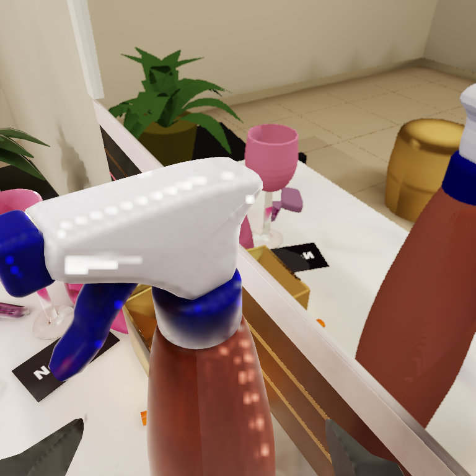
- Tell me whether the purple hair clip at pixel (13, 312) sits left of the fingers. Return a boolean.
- true
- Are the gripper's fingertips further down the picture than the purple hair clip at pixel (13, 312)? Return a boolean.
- True.
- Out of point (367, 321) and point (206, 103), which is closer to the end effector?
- It's point (367, 321).
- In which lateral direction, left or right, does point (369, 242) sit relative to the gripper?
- Right, as far as I can tell.
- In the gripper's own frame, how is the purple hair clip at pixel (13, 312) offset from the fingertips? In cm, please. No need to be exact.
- Move the gripper 21cm left, 5cm down and 27cm forward.
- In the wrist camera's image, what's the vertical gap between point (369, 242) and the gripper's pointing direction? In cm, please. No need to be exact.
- Jog 6cm up.
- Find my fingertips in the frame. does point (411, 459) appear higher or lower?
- Point (411, 459) is lower in the frame.
